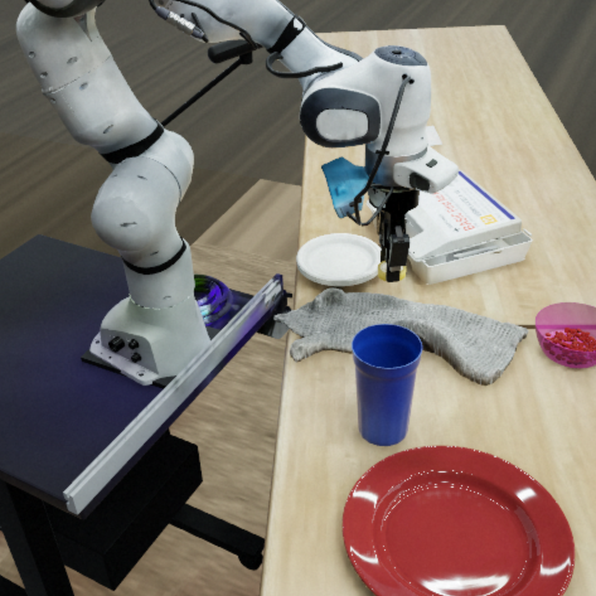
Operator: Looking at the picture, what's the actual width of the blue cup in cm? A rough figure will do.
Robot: 7
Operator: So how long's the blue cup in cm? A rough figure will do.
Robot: 16
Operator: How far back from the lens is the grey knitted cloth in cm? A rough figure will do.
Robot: 124
